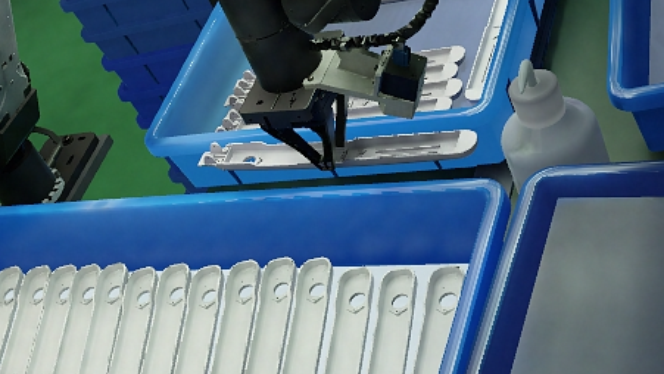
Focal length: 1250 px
Query: Is the spot at pixel [52, 243] nearer the camera than the spot at pixel [248, 65] is? (yes/no)
Result: Yes
Query: Is the spot at pixel [489, 256] nearer the camera than the spot at pixel [62, 173] is? (yes/no)
Result: Yes
Query: Is the spot at pixel [283, 327] nearer the camera than the spot at pixel [21, 100] is? (yes/no)
Result: Yes
Query: Tell me the distance from the viewpoint to the long white plastic strip at pixel [423, 143]. Round it.
Result: Approx. 105 cm
Query: Report the depth value at the spot at pixel [414, 87]. Round it.
Result: Approx. 97 cm
Query: What distance is there between the long white plastic strip at pixel [423, 143] and the spot at pixel [248, 65]? Round it.
Result: Approx. 41 cm
